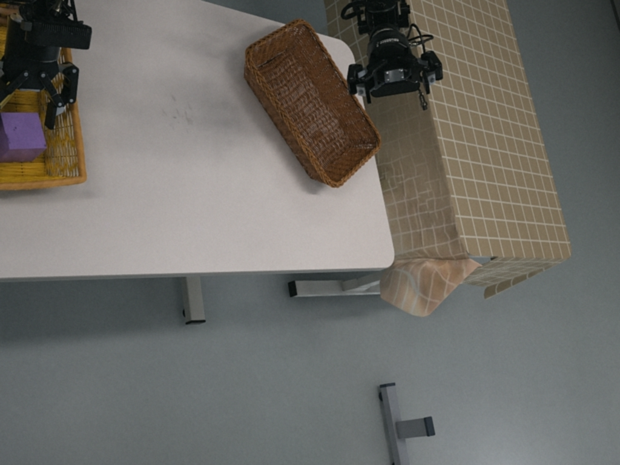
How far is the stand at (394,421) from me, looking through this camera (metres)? 2.51
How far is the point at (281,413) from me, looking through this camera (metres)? 2.25
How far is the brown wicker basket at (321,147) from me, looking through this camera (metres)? 1.59
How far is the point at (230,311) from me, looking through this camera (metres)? 2.24
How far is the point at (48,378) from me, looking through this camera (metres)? 1.79
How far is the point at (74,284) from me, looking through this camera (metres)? 1.91
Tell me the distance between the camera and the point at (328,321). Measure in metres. 2.51
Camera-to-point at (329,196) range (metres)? 1.57
